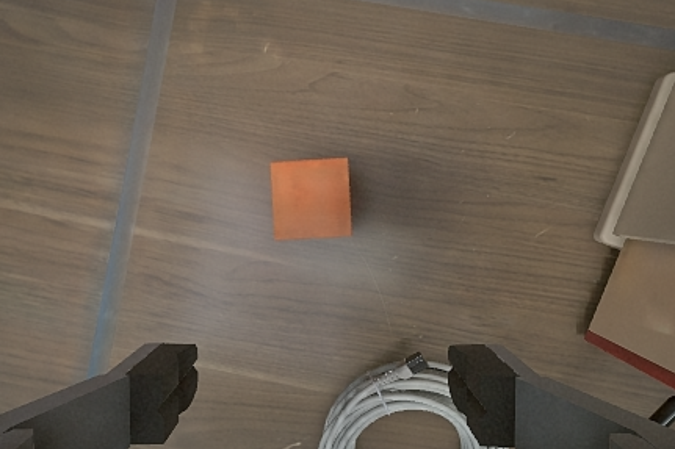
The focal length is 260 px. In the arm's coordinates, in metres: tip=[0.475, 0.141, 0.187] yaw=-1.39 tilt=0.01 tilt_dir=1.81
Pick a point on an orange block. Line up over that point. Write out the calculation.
Orange block: at (306, 205)
Going straight down, the gripper lands at: (327, 258)
Offset right in the picture ~ -0.014 m
Offset up in the picture ~ 0.048 m
Picture right, in the arm's axes = (cos(yaw), sin(yaw)) = (cos(-1.39), sin(-1.39)) = (0.180, -0.984)
Picture up, in the arm's axes = (-sin(yaw), cos(yaw)) = (0.984, 0.180)
Move = offset right * picture right + offset up * picture up = -0.014 * (0.180, -0.984) + 0.048 * (0.984, 0.180) = (0.045, 0.022) m
New position = tip + move = (0.475, 0.141) + (0.045, 0.022) = (0.520, 0.163) m
Distance to move = sqrt(0.045**2 + 0.022**2) = 0.050 m
Lined up already (within 0.02 m)? 0.050 >= 0.02, so no
